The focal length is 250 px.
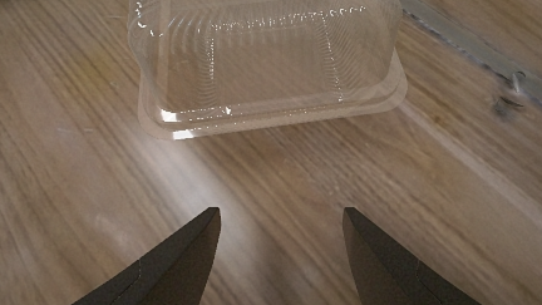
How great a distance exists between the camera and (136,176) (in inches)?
6.24

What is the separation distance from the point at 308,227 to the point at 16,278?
15.7 cm

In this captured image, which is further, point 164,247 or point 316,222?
point 316,222

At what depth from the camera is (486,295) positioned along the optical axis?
12.7cm

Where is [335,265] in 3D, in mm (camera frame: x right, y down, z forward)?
(37, 60, 137)

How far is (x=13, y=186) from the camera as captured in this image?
0.532 feet

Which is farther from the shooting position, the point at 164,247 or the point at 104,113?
the point at 104,113

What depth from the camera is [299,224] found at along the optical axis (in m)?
0.144

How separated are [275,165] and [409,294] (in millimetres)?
105

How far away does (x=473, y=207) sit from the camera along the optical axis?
13.9cm

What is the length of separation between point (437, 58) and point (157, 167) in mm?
209

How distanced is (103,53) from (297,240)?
0.192 m

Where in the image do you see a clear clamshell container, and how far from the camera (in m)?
(198, 6), 0.084 m

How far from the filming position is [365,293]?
0.079 m

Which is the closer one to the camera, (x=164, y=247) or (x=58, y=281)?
(x=164, y=247)

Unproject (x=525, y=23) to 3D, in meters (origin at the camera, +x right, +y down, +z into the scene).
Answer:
(0.203, -0.103, 0.171)

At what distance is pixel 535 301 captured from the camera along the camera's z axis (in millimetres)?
125

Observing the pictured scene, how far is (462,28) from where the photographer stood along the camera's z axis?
17.3 cm
